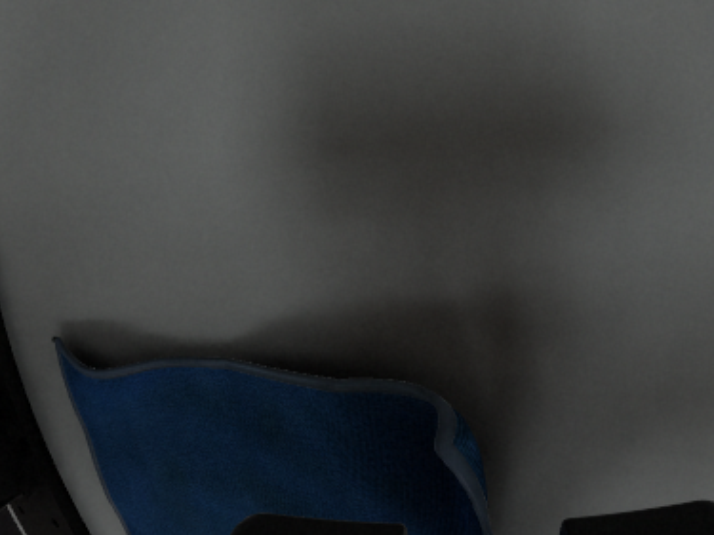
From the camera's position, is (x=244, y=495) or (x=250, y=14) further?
(x=244, y=495)

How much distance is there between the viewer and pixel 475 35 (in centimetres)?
10.8

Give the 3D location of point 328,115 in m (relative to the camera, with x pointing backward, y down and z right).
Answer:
(-0.123, -0.041, -0.009)

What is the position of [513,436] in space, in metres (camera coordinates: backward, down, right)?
(-0.126, 0.050, 0.044)

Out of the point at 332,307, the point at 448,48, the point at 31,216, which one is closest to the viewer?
the point at 448,48

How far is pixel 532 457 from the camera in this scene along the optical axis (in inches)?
4.95

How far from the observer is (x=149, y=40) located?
13.6 centimetres

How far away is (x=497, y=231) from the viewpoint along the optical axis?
0.382 feet

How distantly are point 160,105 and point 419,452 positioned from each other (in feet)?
0.43

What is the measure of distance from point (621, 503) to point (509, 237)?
0.10 metres

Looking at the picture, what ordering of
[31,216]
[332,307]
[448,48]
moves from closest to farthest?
[448,48]
[332,307]
[31,216]

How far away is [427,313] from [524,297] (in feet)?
0.09

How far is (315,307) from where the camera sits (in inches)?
5.32

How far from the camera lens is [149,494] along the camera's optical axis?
0.17 metres

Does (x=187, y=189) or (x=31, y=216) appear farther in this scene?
(x=31, y=216)

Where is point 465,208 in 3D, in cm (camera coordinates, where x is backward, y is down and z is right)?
(-11.8, -1.5, 2.8)

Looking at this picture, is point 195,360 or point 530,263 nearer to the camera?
point 530,263

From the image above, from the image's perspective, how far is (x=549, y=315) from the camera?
0.12 meters

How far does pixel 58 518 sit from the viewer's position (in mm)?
194

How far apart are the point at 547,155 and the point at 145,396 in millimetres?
152

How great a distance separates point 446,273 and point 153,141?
4.02 inches

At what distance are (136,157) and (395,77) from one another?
90 millimetres

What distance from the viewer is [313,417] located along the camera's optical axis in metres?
0.13
